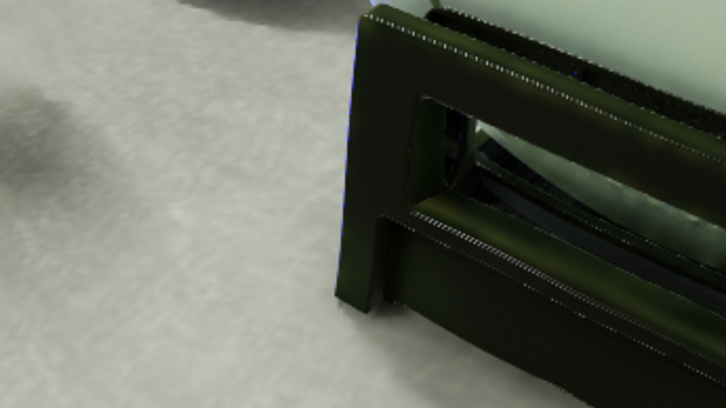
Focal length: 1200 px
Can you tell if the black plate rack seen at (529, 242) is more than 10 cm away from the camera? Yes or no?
Yes
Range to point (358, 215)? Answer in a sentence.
It's about 27 cm away.
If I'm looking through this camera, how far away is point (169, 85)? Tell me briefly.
About 35 cm.
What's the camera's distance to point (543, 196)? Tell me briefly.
Approximately 27 cm.
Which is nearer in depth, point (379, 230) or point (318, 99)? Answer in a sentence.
Point (379, 230) is closer to the camera.
